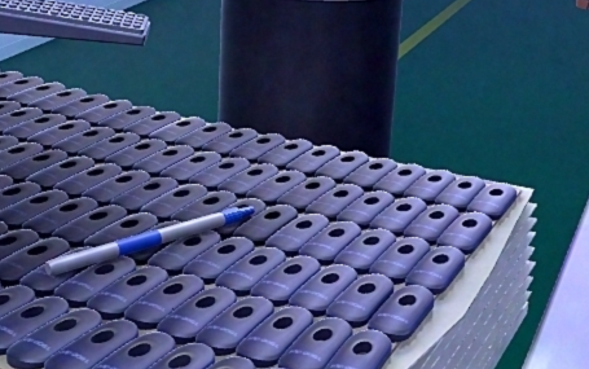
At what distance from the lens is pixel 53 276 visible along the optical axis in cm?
60.5

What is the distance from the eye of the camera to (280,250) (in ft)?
2.119

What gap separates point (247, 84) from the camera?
35.72 inches

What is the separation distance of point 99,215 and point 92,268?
0.076 meters

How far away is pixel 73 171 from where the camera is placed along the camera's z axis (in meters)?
0.745

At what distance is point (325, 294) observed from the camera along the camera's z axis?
0.596 metres

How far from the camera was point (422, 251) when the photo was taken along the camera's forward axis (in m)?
0.650

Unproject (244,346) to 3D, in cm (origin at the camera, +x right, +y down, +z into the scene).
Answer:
(-2.5, 7.9, 54.5)

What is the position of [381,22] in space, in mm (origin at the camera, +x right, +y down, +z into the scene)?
(71, -133, 890)

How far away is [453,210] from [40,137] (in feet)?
1.000

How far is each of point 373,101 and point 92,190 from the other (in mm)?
291

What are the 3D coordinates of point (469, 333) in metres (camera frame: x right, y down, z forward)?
(0.107, 0.091, 0.673)

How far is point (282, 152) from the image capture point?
2.598 ft

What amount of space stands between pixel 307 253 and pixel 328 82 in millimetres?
274

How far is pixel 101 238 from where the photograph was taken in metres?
0.650

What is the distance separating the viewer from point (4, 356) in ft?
1.772
